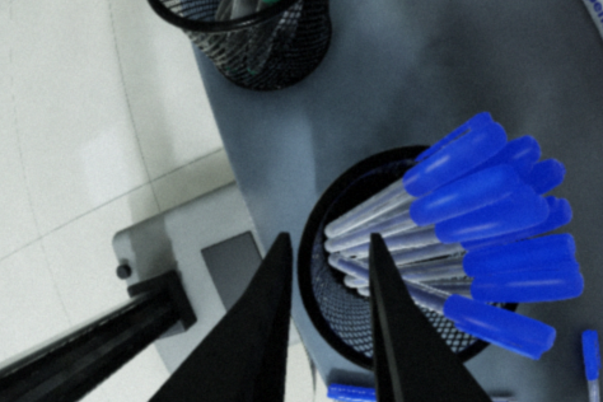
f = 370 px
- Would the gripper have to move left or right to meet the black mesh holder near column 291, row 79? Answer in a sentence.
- To line up with the black mesh holder near column 291, row 79, the gripper must shift left.
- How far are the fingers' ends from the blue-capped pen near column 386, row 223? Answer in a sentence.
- Measured from the fingertips, the blue-capped pen near column 386, row 223 is 3.2 cm away.
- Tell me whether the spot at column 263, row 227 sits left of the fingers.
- Yep
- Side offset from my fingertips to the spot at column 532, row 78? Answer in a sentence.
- Measured sideways from the fingers, the position of the spot at column 532, row 78 is 13.8 cm right.
